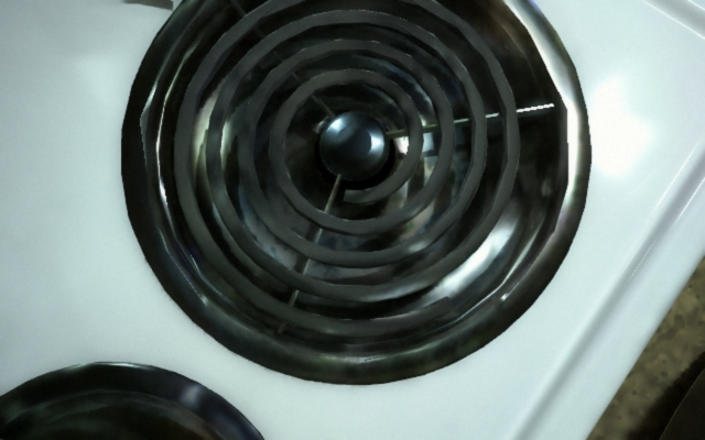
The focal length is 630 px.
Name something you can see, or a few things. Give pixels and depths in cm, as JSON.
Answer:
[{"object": "stove coil", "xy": [354, 138], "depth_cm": 30.6}]

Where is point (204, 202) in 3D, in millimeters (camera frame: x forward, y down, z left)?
(331, -9, 78)

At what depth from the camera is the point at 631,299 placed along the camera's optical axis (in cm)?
29.2

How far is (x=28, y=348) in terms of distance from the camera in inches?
12.08

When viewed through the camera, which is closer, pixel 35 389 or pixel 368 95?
pixel 35 389

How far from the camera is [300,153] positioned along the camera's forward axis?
34.0 cm

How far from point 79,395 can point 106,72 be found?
0.16 m

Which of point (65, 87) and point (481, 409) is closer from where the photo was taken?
point (481, 409)

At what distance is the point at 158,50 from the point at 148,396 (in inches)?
6.79

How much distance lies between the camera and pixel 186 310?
0.30 metres

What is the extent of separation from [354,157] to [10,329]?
0.19m

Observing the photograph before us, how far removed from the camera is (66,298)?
0.31 m

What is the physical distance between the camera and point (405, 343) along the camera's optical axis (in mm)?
303

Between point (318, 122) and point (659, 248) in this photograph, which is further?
point (318, 122)

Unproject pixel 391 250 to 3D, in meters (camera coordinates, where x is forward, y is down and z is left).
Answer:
(0.295, 0.014, -0.018)

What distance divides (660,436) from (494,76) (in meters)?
0.20

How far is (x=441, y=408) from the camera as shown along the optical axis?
294 millimetres

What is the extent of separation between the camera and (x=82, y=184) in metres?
0.32
